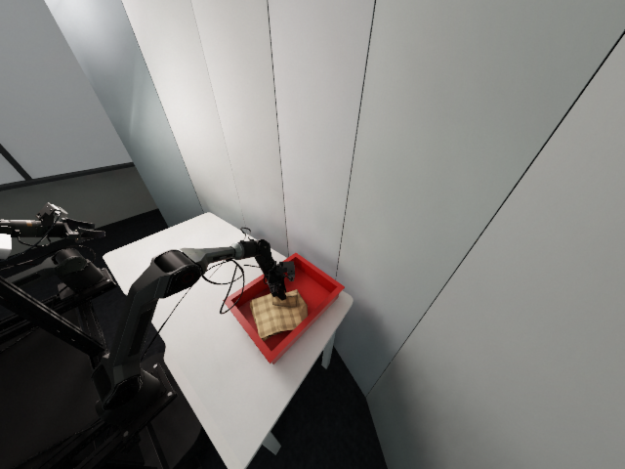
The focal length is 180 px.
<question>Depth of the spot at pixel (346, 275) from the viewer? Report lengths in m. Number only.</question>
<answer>0.886</answer>
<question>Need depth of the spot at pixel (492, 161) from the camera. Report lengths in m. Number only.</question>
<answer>0.326</answer>
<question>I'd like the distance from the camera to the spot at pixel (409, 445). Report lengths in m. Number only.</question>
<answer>0.690</answer>
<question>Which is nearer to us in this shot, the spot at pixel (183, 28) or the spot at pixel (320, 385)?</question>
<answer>spot at pixel (183, 28)</answer>
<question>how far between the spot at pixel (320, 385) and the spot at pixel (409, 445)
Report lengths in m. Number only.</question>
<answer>0.584</answer>
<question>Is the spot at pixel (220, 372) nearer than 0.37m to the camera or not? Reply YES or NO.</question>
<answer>NO</answer>
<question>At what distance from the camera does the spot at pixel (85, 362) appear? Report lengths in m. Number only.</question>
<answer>0.586</answer>
